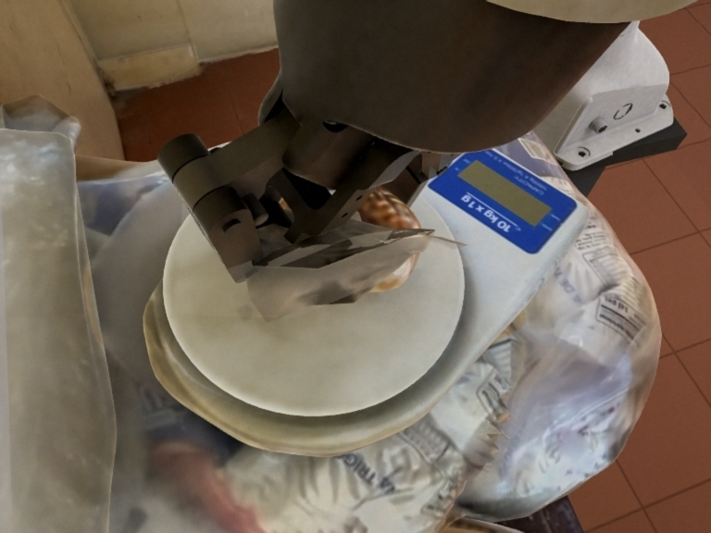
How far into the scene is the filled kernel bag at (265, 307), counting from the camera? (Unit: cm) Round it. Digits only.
15
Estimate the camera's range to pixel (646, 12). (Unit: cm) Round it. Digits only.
8
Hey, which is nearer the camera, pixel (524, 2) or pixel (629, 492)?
pixel (524, 2)
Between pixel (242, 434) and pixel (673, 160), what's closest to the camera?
pixel (242, 434)
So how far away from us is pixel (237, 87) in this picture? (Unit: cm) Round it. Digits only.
174
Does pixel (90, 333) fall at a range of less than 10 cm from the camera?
No
